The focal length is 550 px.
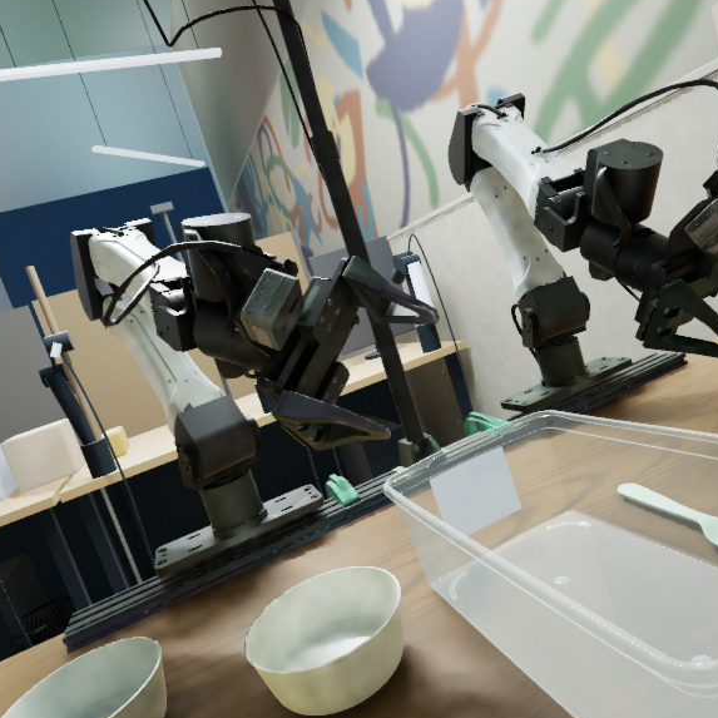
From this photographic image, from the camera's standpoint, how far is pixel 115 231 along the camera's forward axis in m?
0.655

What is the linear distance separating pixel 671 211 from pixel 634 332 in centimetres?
33.2

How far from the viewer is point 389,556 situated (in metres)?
0.555

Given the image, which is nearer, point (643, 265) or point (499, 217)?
point (643, 265)

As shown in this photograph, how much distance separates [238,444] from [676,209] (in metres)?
1.097

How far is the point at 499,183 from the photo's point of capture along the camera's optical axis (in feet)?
2.610

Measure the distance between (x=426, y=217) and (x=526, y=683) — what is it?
200.4 centimetres

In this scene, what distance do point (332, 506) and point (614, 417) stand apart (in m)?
0.392

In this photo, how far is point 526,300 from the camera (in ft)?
2.535

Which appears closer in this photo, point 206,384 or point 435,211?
point 206,384

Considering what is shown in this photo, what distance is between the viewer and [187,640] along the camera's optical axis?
522 mm

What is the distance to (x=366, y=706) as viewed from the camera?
365 mm

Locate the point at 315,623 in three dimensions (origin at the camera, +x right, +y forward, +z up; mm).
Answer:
(-36, 451, -217)

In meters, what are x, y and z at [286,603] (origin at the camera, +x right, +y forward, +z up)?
(-0.059, 0.446, -0.198)

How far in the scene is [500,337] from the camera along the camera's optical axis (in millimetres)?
1995

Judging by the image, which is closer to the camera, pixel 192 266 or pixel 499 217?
pixel 192 266

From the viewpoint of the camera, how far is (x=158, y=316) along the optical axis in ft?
1.726
